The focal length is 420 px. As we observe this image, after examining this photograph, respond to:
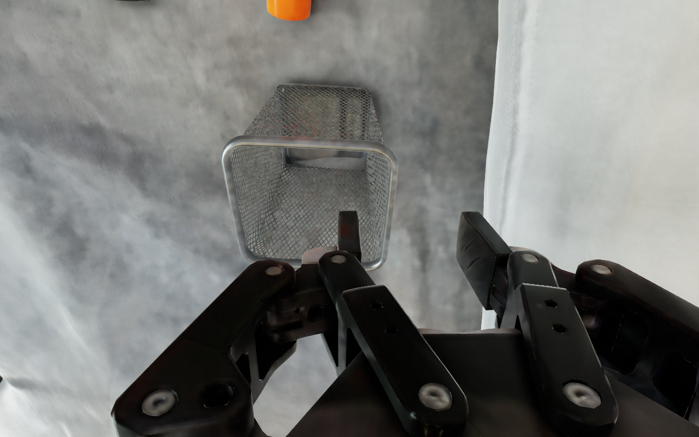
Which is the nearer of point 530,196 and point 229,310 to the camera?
point 229,310

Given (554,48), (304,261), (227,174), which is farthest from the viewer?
(227,174)

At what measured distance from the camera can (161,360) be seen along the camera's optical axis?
0.277ft

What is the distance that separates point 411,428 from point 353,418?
0.43 inches

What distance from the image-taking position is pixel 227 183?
0.793ft

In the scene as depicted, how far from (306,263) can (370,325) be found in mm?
47

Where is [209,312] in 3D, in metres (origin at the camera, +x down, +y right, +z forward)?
(0.022, -0.033, 0.099)

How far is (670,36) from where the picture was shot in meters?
0.12

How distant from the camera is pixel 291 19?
0.26 meters

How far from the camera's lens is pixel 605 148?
0.15 m

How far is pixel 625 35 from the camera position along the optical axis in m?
0.13

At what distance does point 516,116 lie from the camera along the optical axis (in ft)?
0.60

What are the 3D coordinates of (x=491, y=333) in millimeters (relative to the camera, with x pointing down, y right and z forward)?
(27, 33, 98)

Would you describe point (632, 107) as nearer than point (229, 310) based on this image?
No

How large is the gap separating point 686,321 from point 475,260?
0.06 metres

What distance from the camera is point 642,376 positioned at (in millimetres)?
109

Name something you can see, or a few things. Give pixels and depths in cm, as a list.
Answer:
- grey mesh cup [319, 127]: 32.8 cm

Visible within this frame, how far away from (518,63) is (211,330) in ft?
0.52
